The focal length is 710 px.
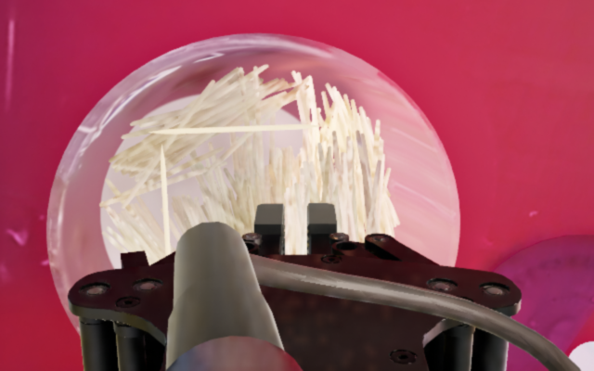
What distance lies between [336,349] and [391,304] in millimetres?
30

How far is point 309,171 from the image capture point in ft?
0.885

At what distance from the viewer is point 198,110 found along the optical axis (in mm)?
265

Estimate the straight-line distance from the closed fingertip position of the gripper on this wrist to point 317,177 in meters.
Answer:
0.068

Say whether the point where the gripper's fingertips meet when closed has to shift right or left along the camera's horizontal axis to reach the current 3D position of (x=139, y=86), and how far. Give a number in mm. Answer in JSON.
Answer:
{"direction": "left", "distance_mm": 52}

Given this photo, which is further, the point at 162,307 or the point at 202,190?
the point at 202,190

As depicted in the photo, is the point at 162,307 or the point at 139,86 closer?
the point at 162,307

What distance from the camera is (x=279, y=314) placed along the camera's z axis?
132mm

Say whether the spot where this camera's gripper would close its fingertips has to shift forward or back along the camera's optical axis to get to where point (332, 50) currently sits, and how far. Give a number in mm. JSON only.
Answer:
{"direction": "forward", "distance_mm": 26}

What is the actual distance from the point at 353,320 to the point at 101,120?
0.140 meters

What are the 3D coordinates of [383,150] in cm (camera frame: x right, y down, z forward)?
(3.4, -1.4, 28.2)

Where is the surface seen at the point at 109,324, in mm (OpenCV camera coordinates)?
(-38, 28, 143)

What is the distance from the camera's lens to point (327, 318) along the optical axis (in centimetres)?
13.1

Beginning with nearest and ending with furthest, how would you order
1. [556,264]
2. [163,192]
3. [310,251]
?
1. [310,251]
2. [163,192]
3. [556,264]

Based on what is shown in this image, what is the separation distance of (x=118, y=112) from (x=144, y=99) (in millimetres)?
13

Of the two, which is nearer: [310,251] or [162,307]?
[162,307]

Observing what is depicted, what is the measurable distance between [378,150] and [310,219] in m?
0.087

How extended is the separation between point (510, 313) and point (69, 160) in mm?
158

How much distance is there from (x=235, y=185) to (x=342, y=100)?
52 mm

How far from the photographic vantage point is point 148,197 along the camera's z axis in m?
0.278

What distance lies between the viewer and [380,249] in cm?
17.5

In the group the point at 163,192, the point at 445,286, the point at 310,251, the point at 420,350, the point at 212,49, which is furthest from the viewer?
the point at 163,192

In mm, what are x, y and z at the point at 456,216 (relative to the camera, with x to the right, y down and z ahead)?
(58, 11, 259)

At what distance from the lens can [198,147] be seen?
0.271m

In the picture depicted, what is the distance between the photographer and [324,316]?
0.432ft

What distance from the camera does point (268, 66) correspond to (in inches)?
10.40

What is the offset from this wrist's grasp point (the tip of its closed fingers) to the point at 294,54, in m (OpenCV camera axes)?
(0.000, -0.059, 0.035)
